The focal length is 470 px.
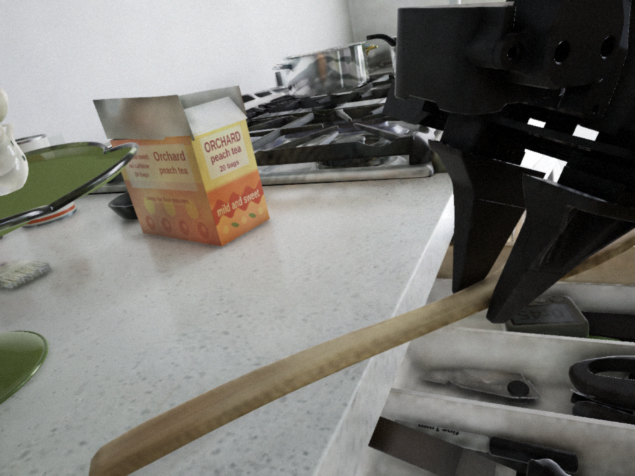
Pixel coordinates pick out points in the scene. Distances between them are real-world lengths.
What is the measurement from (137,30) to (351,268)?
2.674ft

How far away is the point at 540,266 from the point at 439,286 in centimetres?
34.6

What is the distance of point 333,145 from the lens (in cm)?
56.6

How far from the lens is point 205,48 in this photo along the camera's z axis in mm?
1105

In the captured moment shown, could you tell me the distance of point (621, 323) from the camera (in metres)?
0.45

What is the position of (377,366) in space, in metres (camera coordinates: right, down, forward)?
(0.033, 0.071, 0.257)

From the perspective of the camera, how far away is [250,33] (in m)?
1.27

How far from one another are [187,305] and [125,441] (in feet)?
0.56

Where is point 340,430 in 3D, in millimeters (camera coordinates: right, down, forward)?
(10, 87, 211)

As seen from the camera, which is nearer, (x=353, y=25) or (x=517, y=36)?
(x=517, y=36)

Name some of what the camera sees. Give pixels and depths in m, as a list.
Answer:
- steel pot (336, 61): 1.048 m
- black utensil (582, 378): 0.358 m
- wooden spatula (338, 353): 0.193 m
- tea box (185, 136): 0.402 m

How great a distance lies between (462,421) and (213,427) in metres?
0.25

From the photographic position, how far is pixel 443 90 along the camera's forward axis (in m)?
0.15

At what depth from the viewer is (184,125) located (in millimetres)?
398

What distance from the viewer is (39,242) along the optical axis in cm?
56.9

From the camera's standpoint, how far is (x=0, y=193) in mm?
272

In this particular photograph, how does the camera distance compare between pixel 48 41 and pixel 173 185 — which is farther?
pixel 48 41

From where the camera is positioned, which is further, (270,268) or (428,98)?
(270,268)
